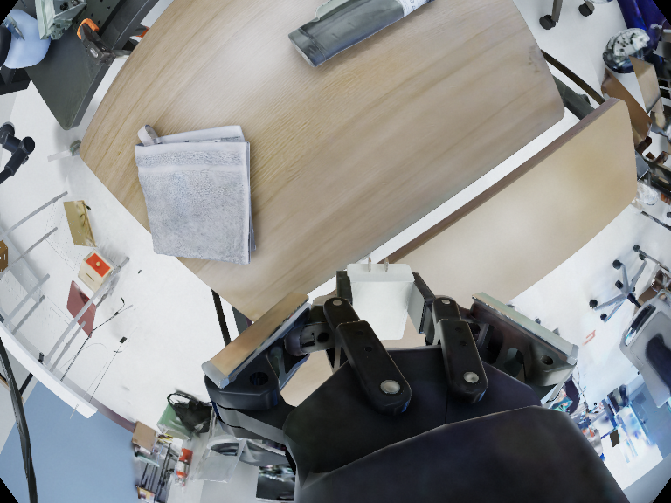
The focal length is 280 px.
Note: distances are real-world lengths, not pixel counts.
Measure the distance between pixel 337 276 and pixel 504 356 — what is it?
0.319ft

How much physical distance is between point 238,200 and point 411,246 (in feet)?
0.72

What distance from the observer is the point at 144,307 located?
1.43 m

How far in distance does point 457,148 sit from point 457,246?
15.4 cm

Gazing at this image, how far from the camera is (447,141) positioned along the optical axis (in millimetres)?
316

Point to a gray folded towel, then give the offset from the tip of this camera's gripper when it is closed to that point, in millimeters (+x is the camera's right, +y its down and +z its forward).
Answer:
(219, 226), offset (-183, -55, 186)

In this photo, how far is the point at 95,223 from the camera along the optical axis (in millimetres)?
1123

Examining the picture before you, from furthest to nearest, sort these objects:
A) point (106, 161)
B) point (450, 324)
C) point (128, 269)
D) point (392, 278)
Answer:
point (128, 269) → point (106, 161) → point (392, 278) → point (450, 324)

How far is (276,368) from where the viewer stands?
100 mm

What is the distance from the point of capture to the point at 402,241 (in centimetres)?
120.6

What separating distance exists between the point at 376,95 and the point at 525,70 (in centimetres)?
21.8

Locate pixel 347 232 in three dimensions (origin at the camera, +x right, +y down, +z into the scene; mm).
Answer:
(16, -26, 385)

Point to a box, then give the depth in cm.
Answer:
(96, 276), 101.7 cm

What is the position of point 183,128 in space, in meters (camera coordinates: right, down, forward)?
(-0.196, -0.159, 0.300)

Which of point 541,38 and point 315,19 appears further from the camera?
point 541,38

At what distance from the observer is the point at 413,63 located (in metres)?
0.27

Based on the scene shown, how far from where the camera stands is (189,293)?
136.2 cm

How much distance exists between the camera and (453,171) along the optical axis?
0.34m

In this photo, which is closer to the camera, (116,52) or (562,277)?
(116,52)
